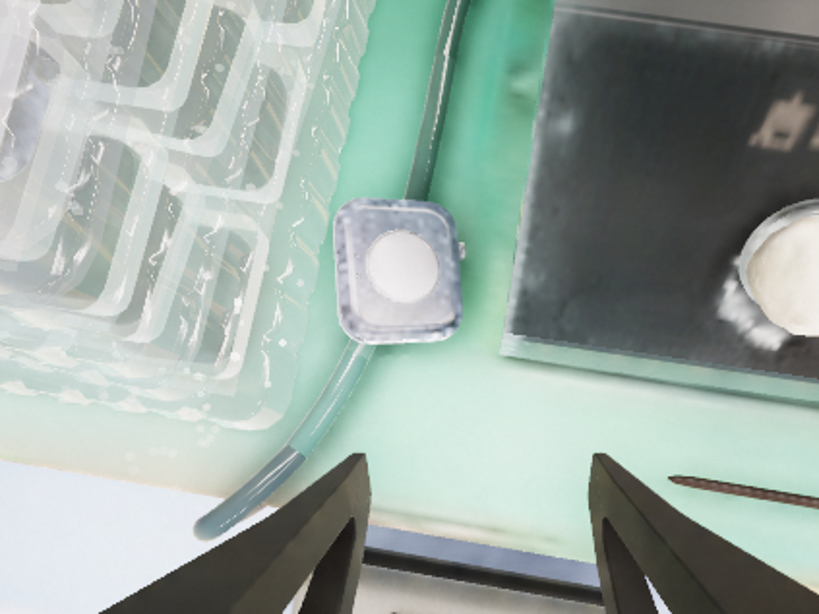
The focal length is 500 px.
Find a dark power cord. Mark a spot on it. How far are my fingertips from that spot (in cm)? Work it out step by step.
Where the fingertips would meet: pixel (479, 473), depth: about 12.0 cm
Dark power cord: pixel (318, 413), depth: about 15.2 cm
Forward = object depth - fingertip depth = 15.2 - 12.0 = 3.2 cm
Right of the fingertips: about -4.9 cm
Down from the fingertips: about -1.1 cm
Distance = sqrt(forward^2 + right^2 + down^2) = sqrt(3.2^2 + (-4.9)^2 + (-1.1)^2) = 6.0 cm
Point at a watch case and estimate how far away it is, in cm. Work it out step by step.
Position in the image: (415, 268)
Edges: (399, 199), (399, 342)
Size in the image = 342 - 199 = 143 px
True size: about 4.4 cm
Depth = focal length * true size / size in the image = 500 * 4.4 / 143 = 15.4 cm
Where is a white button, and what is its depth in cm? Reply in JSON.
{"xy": [806, 276], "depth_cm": 9.8}
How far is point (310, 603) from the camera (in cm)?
9.8
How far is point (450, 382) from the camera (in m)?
0.165
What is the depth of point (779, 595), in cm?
6.1
